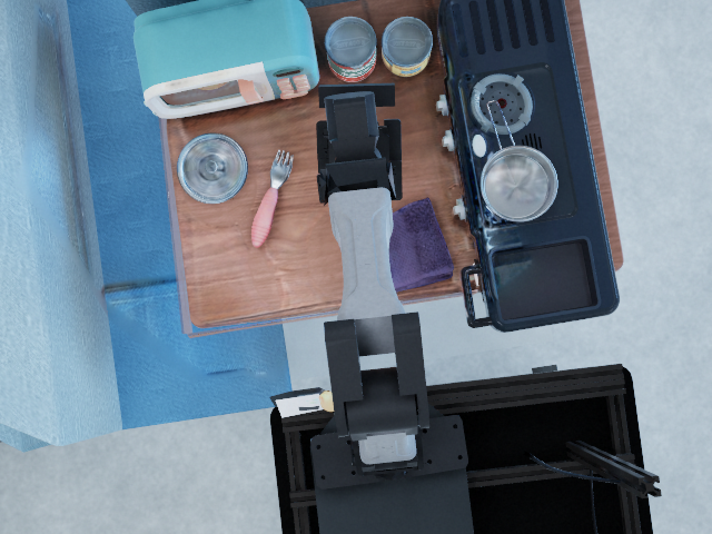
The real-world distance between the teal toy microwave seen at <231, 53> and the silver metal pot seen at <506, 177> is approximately 0.38 m.
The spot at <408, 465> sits 1.31 m from the camera.
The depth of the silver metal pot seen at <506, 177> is 1.43 m.
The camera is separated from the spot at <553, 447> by 1.50 m.
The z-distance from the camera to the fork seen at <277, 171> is 1.49 m.
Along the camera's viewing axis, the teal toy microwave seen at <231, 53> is 1.35 m out.
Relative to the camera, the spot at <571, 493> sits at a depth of 1.49 m.
